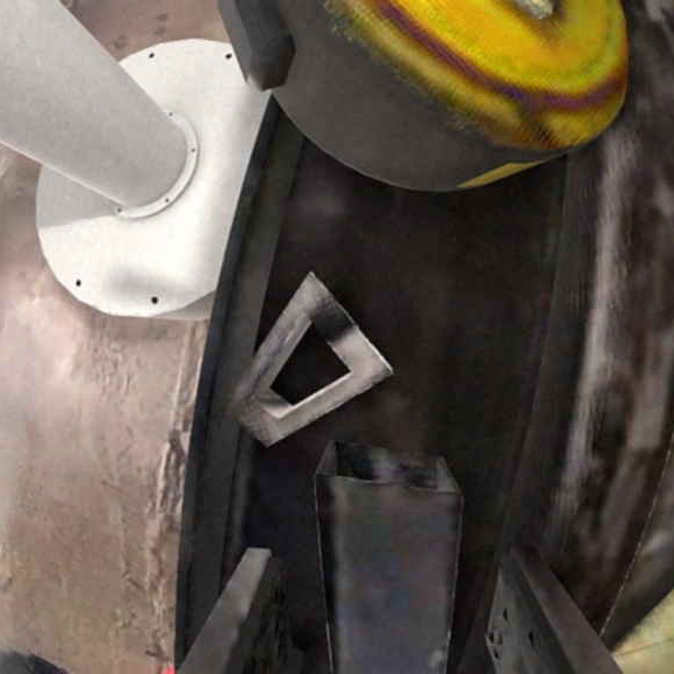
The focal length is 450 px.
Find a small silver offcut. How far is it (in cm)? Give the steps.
Location: (256, 398)
Endpoints: (231, 419), (353, 321)
Apparent span = √((353 − 231)² + (419 − 321)²) = 156 px
Real span ≈ 3.1 cm
Distance from the camera = focal length × real span / apparent span = 450 × 3.1 / 156 = 8.9 cm
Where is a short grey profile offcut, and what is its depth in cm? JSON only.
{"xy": [411, 593], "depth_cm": 7.4}
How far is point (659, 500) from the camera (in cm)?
7.4
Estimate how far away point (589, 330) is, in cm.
7.3
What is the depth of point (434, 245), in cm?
10.1
